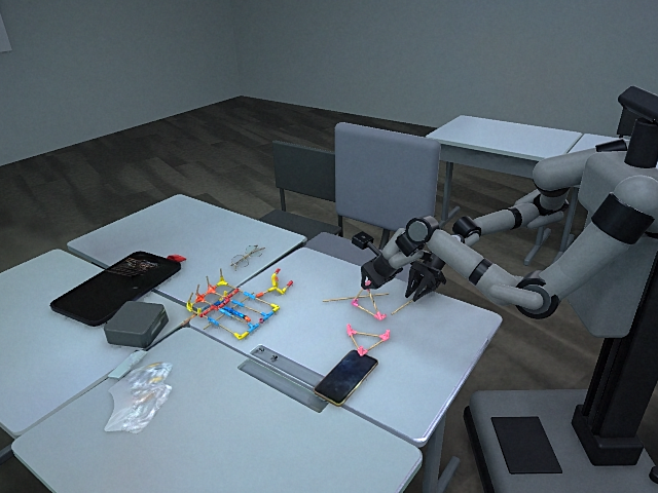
How far from the camera would you say the surface at 47,306 is?

1.44 m, roughly.

What is the depth separation between the dark grey box at 126,326 and the chair at 402,179, the farther of the two?

The gap is 0.60 m.

What distance separates the chair at 402,179 from the pale green rectangular block at 124,370?

About 1.15 m.

Determine whether the black rounded slab at 76,305 is located at a distance greater than 2 m from the camera. Answer yes or no.

no

By how much does the camera's distance to the surface at 333,238 exceed its distance to the clear bag at 144,402?

The surface at 333,238 is farther by 1.02 m.

Quick check: how far is the clear bag at 144,402 from the dark grey box at 126,326?

Roughly 0.24 m in a straight line.

Please tell me the depth of the black phone at 353,362 as seen from the camera.

Somewhere near 1.19 m.

What depth does the camera see the pale green rectangular block at 124,370 at?

Close to 1.19 m.

